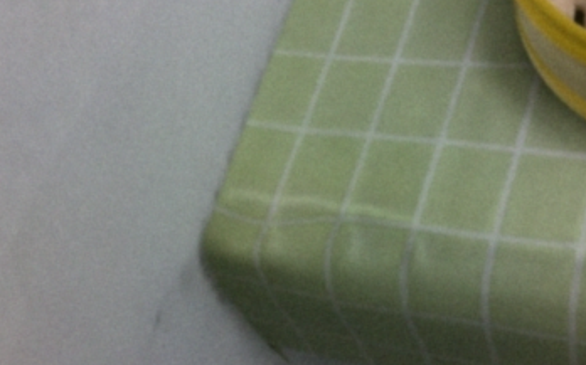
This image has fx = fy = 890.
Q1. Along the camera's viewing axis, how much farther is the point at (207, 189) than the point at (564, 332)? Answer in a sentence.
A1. Subtracting the depth of the point at (564, 332) from that of the point at (207, 189) gives 3.4 inches.

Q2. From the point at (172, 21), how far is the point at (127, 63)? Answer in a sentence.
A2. The point at (127, 63) lies at a distance from the point at (172, 21) of about 1.7 inches.

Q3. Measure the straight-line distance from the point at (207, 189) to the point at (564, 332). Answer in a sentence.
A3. As the crow flies, the point at (207, 189) to the point at (564, 332) is 8.0 inches.

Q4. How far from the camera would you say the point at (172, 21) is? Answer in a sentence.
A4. The point at (172, 21) has a depth from the camera of 17.7 inches.

